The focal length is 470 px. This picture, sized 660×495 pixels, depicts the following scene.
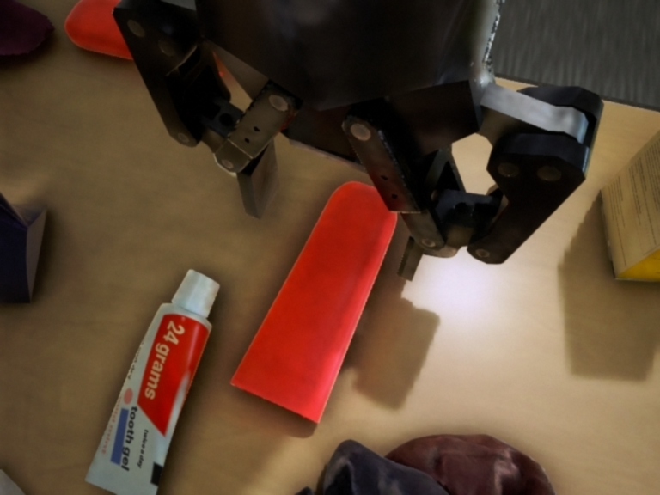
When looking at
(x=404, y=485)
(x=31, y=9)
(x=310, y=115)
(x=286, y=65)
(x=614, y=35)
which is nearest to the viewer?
(x=286, y=65)

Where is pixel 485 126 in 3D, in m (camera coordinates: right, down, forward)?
(0.042, -0.032, 0.126)

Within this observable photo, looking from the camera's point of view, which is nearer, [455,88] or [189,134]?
[455,88]

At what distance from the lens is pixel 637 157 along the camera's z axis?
219 mm

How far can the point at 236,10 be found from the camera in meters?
0.091

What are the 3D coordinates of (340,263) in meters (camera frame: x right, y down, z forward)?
(0.005, 0.007, 0.216)

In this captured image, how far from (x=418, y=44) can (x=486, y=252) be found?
0.088m

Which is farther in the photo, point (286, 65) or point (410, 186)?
point (410, 186)

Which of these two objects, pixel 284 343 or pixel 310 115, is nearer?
pixel 310 115

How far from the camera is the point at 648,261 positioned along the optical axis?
211mm

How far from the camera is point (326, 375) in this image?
198 millimetres

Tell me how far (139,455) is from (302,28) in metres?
0.186

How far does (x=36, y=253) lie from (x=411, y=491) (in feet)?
0.677

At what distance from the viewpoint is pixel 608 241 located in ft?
0.782

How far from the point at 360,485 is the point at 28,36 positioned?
1.073 feet

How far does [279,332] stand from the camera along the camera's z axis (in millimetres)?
204

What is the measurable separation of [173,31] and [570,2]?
158.7 cm

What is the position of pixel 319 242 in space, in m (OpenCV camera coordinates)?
(-0.005, -0.002, 0.222)

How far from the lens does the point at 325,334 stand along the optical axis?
20.3 centimetres

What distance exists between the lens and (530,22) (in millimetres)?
1345

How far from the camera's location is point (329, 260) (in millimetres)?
217

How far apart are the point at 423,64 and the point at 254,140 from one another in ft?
0.245

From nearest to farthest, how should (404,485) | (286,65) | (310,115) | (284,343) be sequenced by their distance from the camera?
(286,65), (310,115), (404,485), (284,343)
